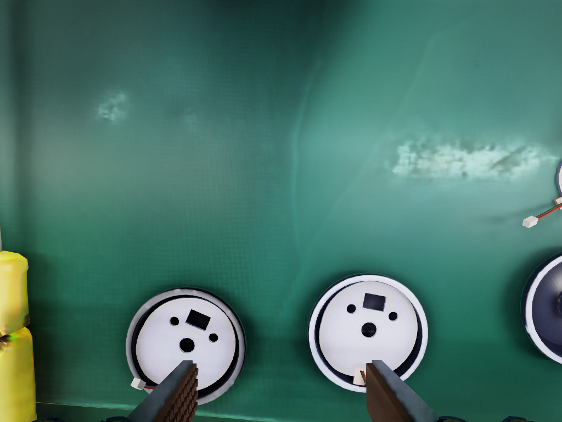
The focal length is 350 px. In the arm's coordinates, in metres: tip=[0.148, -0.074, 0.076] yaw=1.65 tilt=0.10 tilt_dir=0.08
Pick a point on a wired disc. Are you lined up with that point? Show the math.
Wired disc: pixel (530, 221)
Going straight down, the gripper lands at: (281, 339)
Error right in the image ≈ 0.131 m
Error up in the image ≈ 0.071 m
Image right, in the arm's axes = (cos(yaw), sin(yaw)) = (cos(1.65), sin(1.65)) = (-0.079, 0.997)
Image up, in the arm's axes = (-sin(yaw), cos(yaw)) = (-0.997, -0.079)
Move = error right × image right + error up × image up = 0.131 × (-0.079, 0.997) + 0.071 × (-0.997, -0.079) = (-0.081, 0.125) m
New position = tip + move = (0.148, -0.074) + (-0.081, 0.125) = (0.067, 0.051) m
Distance to move = √((-0.081)² + 0.125²) = 0.149 m
Lined up (within 0.02 m)? 0.149 ≥ 0.02, so no
